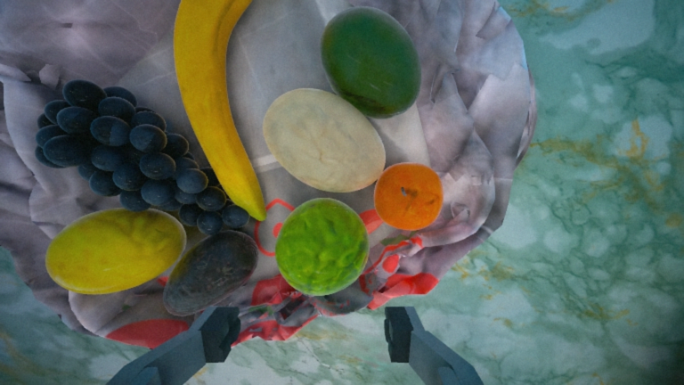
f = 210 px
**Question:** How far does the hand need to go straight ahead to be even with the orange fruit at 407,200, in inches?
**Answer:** about 1.5 inches

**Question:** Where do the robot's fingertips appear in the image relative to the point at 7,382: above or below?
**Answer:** above

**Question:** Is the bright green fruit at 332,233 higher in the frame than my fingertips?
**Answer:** yes

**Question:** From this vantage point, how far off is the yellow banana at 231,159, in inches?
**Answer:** about 6.3 inches

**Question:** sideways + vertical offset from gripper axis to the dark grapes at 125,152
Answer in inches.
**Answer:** left: 5.2 inches, then up: 3.4 inches

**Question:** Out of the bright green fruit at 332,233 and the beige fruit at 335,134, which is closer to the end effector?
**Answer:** the bright green fruit

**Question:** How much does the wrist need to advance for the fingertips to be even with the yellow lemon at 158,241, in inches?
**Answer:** about 1.7 inches

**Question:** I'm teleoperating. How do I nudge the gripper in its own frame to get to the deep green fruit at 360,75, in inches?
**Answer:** right: 1.0 inches, then up: 5.0 inches, then forward: 1.2 inches

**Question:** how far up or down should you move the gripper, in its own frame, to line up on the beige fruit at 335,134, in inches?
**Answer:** up: 3.8 inches

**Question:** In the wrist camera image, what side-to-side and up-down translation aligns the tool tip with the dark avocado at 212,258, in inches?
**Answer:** left: 3.0 inches, then up: 0.4 inches

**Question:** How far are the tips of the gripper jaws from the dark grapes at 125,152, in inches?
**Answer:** about 6.4 inches

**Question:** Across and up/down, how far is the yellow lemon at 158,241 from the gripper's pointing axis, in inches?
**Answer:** left: 4.6 inches, then up: 0.9 inches

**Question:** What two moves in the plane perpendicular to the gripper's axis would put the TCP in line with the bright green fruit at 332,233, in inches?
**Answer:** right: 0.4 inches, then up: 1.4 inches

